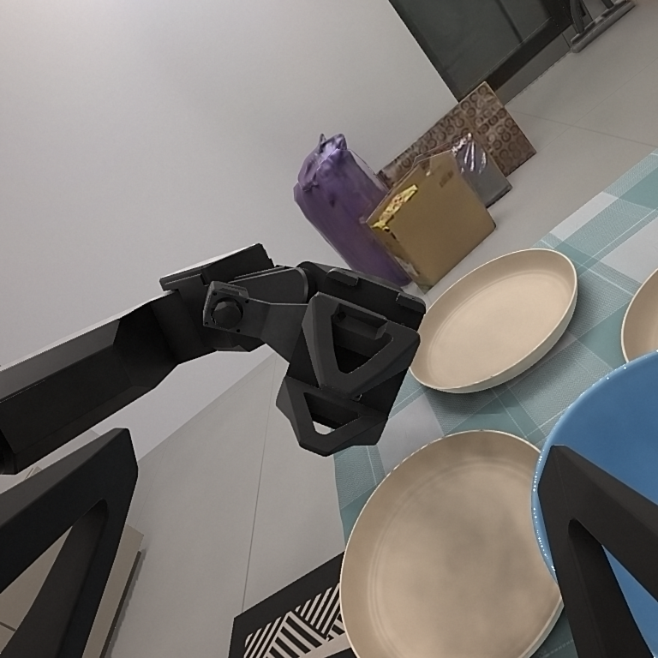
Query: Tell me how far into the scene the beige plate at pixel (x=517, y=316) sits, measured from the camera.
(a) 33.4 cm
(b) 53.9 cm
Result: (b) 53.9 cm
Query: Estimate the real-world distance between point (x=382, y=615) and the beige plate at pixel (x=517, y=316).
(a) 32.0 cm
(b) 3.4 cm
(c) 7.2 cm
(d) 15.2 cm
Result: (a) 32.0 cm
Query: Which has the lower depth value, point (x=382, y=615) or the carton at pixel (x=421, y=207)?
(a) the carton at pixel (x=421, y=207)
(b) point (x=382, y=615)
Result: (b) point (x=382, y=615)
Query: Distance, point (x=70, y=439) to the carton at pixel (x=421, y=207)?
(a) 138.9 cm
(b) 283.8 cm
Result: (a) 138.9 cm
